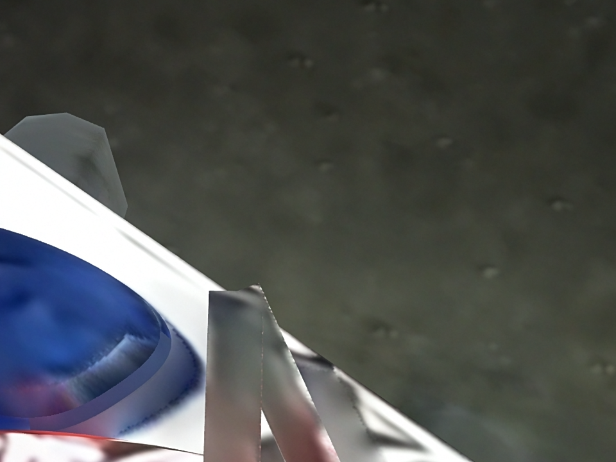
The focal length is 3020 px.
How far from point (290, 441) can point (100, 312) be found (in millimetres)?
145

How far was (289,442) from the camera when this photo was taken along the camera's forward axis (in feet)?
5.911

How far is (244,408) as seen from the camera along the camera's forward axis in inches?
71.12

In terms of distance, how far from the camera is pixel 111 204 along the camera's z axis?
7.626 feet

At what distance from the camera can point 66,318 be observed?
72.29 inches

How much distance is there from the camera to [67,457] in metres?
1.790

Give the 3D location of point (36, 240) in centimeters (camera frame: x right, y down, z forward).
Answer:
(-16.8, 0.6, 187.3)

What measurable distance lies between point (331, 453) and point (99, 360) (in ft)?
0.503

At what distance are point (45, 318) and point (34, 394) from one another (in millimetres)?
49

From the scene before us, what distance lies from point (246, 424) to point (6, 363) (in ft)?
0.492

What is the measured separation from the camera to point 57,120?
2.363 m

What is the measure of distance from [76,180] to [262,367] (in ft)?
1.611

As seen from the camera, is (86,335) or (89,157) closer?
(86,335)

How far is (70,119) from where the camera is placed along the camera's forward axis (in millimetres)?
2383

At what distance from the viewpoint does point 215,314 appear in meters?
1.836

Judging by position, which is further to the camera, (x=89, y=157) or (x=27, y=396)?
(x=89, y=157)

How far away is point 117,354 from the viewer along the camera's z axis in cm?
183.5

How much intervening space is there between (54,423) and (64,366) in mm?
35

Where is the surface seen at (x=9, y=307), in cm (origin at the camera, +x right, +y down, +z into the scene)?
(-18.1, 4.7, 183.5)

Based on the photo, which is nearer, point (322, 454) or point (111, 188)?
point (322, 454)

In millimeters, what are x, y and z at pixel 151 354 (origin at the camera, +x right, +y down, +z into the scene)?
(-96, 75, 1844)
